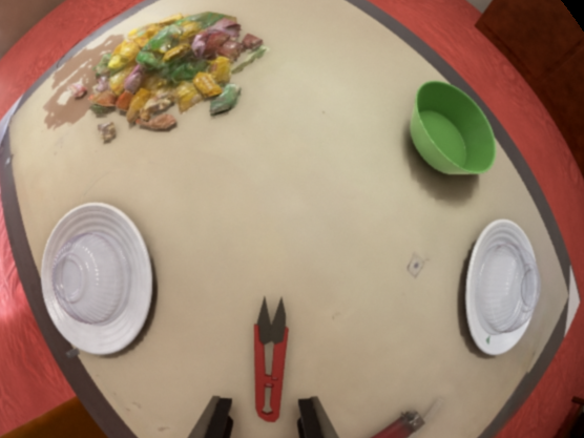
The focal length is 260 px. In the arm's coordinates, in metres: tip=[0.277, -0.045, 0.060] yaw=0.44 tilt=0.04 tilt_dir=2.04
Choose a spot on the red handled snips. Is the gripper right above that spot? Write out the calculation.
Red handled snips: pixel (276, 378)
Spot straight below the gripper: (266, 385)
Gap right in the picture ≈ 0.008 m
Gap up in the picture ≈ 0.007 m
Picture right, in the arm's axes = (cos(yaw), sin(yaw)) = (cos(0.44), sin(0.44)) = (0.905, 0.426)
Picture up, in the arm's axes = (-sin(yaw), cos(yaw)) = (-0.426, 0.905)
Move = gap right × picture right + gap up × picture up = 0.008 × (0.905, 0.426) + 0.007 × (-0.426, 0.905) = (0.004, 0.010) m
Goal = tip + move = (0.277, -0.045) + (0.004, 0.010) = (0.281, -0.035) m
Distance to move = √(0.004² + 0.010²) = 0.011 m
Lined up (within 0.02 m)? 0.011 < 0.02, so yes
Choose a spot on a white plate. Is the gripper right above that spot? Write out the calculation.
White plate: pixel (495, 345)
Spot straight below the gripper: (266, 385)
Gap right in the picture ≈ 0.219 m
Gap up in the picture ≈ 0.005 m
Picture right, in the arm's axes = (cos(yaw), sin(yaw)) = (cos(0.44), sin(0.44)) = (0.905, 0.426)
Picture up, in the arm's axes = (-sin(yaw), cos(yaw)) = (-0.426, 0.905)
Move = gap right × picture right + gap up × picture up = 0.219 × (0.905, 0.426) + 0.005 × (-0.426, 0.905) = (0.196, 0.098) m
Goal = tip + move = (0.277, -0.045) + (0.196, 0.098) = (0.473, 0.053) m
Distance to move = √(0.196² + 0.098²) = 0.219 m
Lined up (within 0.02 m)? 0.219 ≥ 0.02, so no
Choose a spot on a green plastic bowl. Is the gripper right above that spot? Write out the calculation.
Green plastic bowl: pixel (453, 125)
Spot straight below the gripper: (266, 385)
Gap right in the picture ≈ 0.194 m
Gap up in the picture ≈ 0.229 m
Picture right, in the arm's axes = (cos(yaw), sin(yaw)) = (cos(0.44), sin(0.44)) = (0.905, 0.426)
Picture up, in the arm's axes = (-sin(yaw), cos(yaw)) = (-0.426, 0.905)
Move = gap right × picture right + gap up × picture up = 0.194 × (0.905, 0.426) + 0.229 × (-0.426, 0.905) = (0.078, 0.290) m
Goal = tip + move = (0.277, -0.045) + (0.078, 0.290) = (0.355, 0.245) m
Distance to move = √(0.078² + 0.290²) = 0.300 m
Lined up (within 0.02 m)? 0.300 ≥ 0.02, so no
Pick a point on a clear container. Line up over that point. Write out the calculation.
Clear container: pixel (517, 276)
Spot straight below the gripper: (266, 385)
Gap right in the picture ≈ 0.215 m
Gap up in the picture ≈ 0.072 m
Picture right, in the arm's axes = (cos(yaw), sin(yaw)) = (cos(0.44), sin(0.44)) = (0.905, 0.426)
Picture up, in the arm's axes = (-sin(yaw), cos(yaw)) = (-0.426, 0.905)
Move = gap right × picture right + gap up × picture up = 0.215 × (0.905, 0.426) + 0.072 × (-0.426, 0.905) = (0.164, 0.157) m
Goal = tip + move = (0.277, -0.045) + (0.164, 0.157) = (0.441, 0.112) m
Distance to move = √(0.164² + 0.157²) = 0.227 m
Lined up already (within 0.02 m)? 0.227 ≥ 0.02, so no
